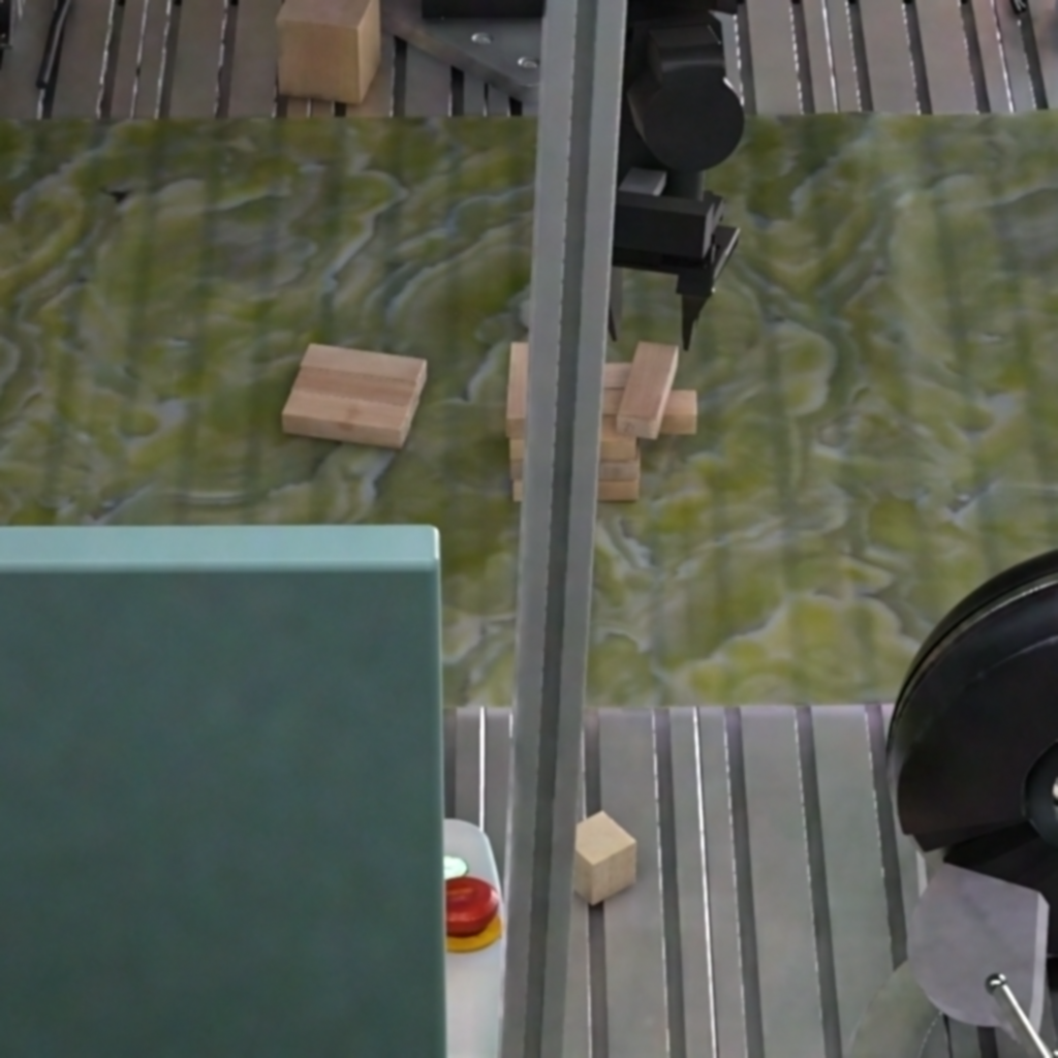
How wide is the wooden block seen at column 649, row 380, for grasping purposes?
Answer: My estimate is 0.03 m.
